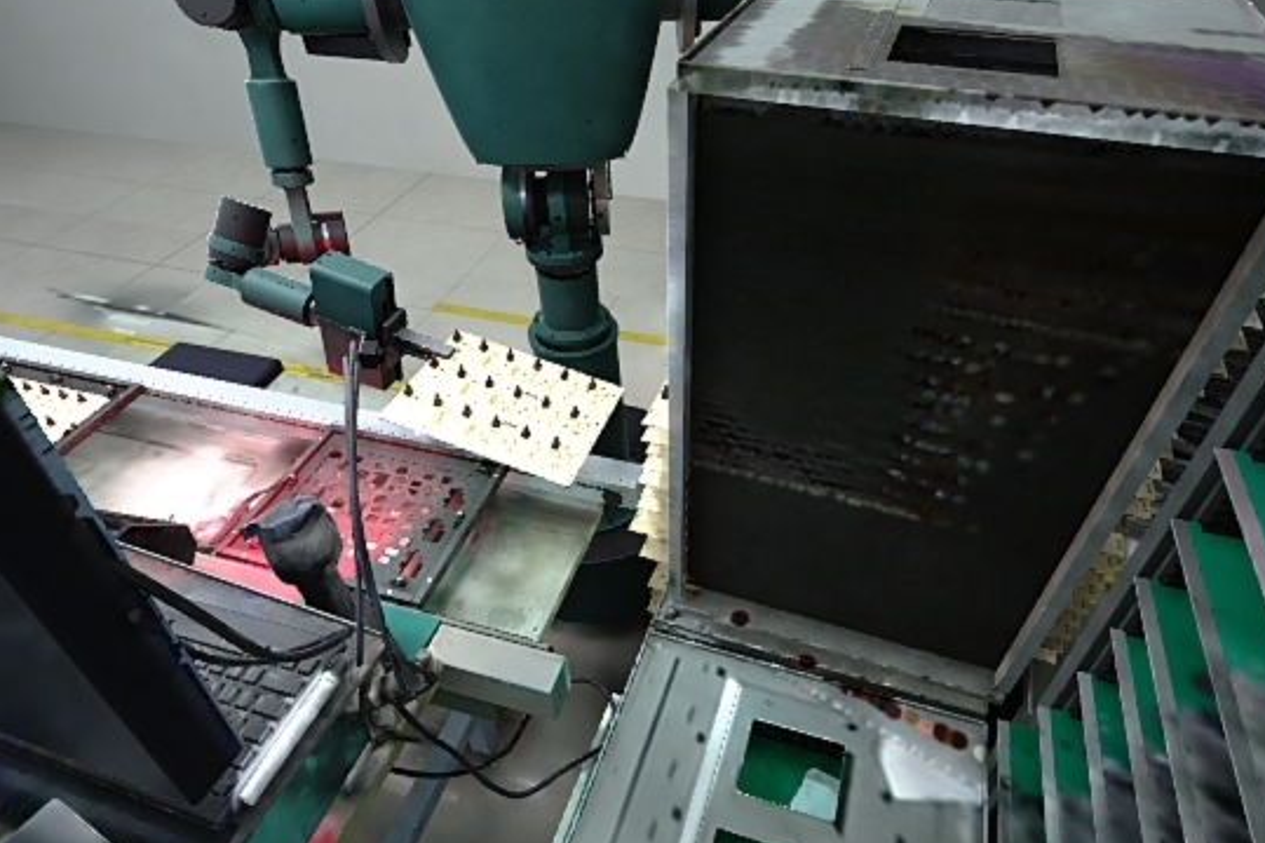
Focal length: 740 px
the cream circuit board @ x=444, y=398 measured width: 212 millimetres.
the cream circuit board @ x=444, y=398 depth: 802 millimetres.
the board rack @ x=921, y=355 / the metal conveyor rails @ x=174, y=402 distance: 1069 millimetres.
